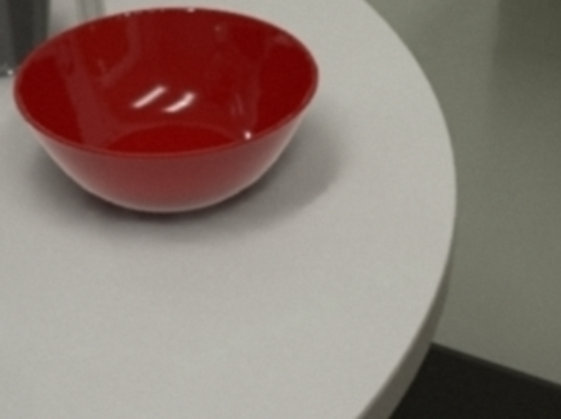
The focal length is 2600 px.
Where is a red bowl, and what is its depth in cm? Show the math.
Location: (239, 98)
Edges: (18, 109), (307, 109)
Apparent size = 307 - 18 = 289 px
Physical size ≈ 15.2 cm
Distance from the camera = focal length * physical size / apparent size = 2600 * 15.2 / 289 = 136.7 cm
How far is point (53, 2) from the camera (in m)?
1.570
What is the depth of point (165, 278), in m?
1.304
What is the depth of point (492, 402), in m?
2.314
